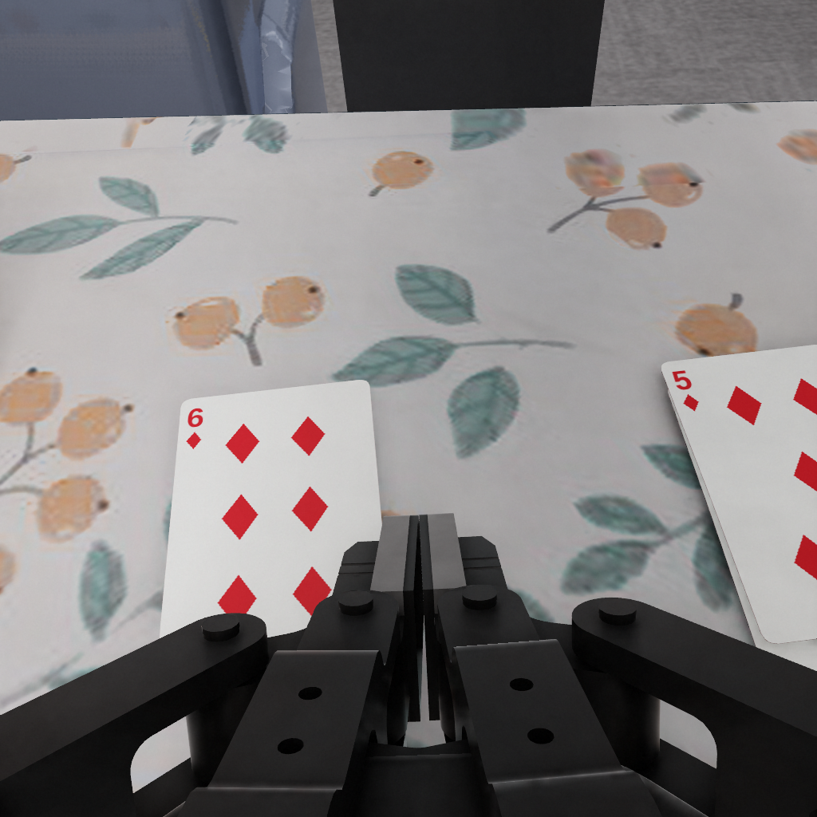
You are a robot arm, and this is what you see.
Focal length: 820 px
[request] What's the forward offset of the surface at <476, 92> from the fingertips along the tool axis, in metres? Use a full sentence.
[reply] The approach-axis offset between the TCP and the surface at <476, 92> is 0.349 metres.
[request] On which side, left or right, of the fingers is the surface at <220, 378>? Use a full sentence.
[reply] With respect to the fingers, the surface at <220, 378> is located on the left.
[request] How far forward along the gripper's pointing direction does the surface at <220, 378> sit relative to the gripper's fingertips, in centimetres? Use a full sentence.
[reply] The approach-axis offset between the TCP and the surface at <220, 378> is 10.8 centimetres.
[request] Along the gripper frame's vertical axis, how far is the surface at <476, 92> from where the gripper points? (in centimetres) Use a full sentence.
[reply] In gripper coordinates, the vertical correction needed to align with the surface at <476, 92> is 13.9 centimetres up.
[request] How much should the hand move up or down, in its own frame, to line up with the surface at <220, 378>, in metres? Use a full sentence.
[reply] The TCP, moving up or down in gripper coordinates to center on the surface at <220, 378>, needs to go 0.018 metres up.
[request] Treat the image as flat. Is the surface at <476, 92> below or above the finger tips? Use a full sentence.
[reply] The surface at <476, 92> appears above the finger tips in the image.
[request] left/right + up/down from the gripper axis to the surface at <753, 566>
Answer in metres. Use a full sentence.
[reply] To center the surface at <753, 566> on the tool axis, the gripper moves 0.082 metres to the right and 0.017 metres down.
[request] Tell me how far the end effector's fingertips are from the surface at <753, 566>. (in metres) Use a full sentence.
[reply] From the fingertips, the distance to the surface at <753, 566> comes to 0.096 metres.
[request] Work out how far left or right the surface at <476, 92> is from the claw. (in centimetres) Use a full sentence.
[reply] The side offset from the fingertips to the surface at <476, 92> works out to 3.2 centimetres to the right.
